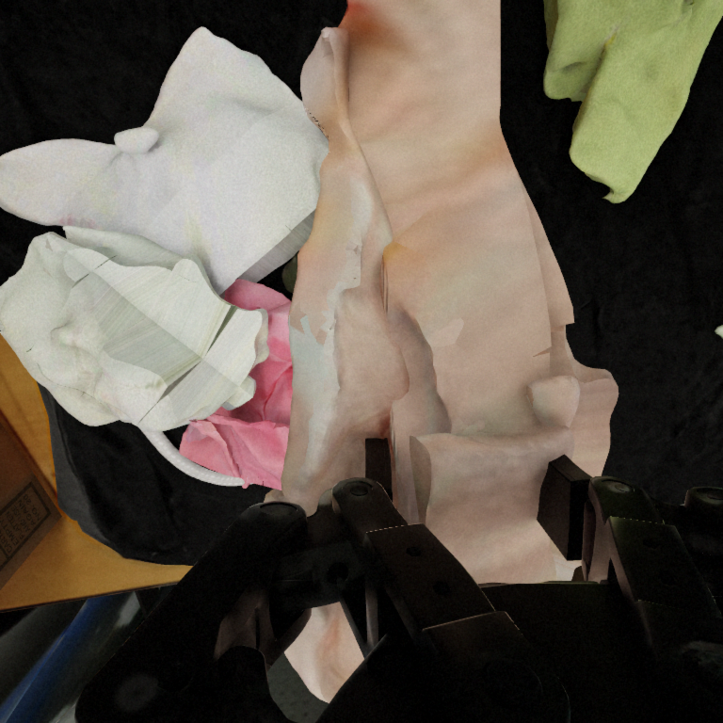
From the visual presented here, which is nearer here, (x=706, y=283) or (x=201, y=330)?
(x=201, y=330)

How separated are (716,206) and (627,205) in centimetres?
6.7

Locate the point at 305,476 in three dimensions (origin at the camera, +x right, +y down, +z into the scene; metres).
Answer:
(-0.016, 0.033, 0.147)

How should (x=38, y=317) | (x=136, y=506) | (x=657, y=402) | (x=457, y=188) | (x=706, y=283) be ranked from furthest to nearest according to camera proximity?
(x=136, y=506), (x=657, y=402), (x=706, y=283), (x=38, y=317), (x=457, y=188)

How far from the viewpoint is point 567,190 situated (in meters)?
0.39

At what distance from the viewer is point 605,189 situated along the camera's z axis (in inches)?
15.52

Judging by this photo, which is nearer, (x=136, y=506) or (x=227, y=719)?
(x=227, y=719)

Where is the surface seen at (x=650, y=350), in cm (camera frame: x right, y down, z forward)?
(24.8, -0.9, 43.9)

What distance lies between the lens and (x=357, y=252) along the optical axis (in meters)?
0.14

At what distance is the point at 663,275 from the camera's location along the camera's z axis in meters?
0.42

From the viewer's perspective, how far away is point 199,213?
1.117 ft

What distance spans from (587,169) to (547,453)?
0.29 meters

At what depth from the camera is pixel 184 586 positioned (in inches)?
3.58

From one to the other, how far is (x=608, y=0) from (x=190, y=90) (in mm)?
269

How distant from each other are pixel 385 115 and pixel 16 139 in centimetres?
35.9

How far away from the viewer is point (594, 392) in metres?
0.17

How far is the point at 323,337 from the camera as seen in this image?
0.14m
